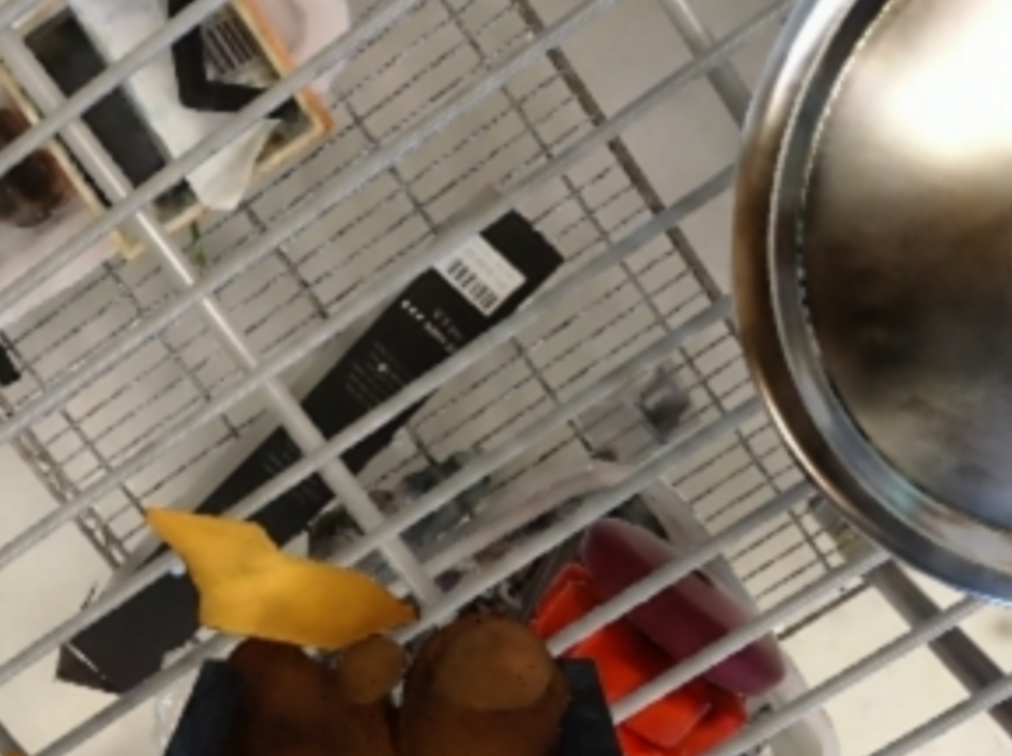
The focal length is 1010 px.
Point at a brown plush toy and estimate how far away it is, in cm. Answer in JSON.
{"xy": [495, 747], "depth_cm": 12.9}
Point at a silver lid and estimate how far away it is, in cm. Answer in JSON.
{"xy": [996, 236], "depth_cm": 11.5}
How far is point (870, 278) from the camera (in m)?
0.118
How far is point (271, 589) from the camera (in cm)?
14.6
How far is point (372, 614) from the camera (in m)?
0.152
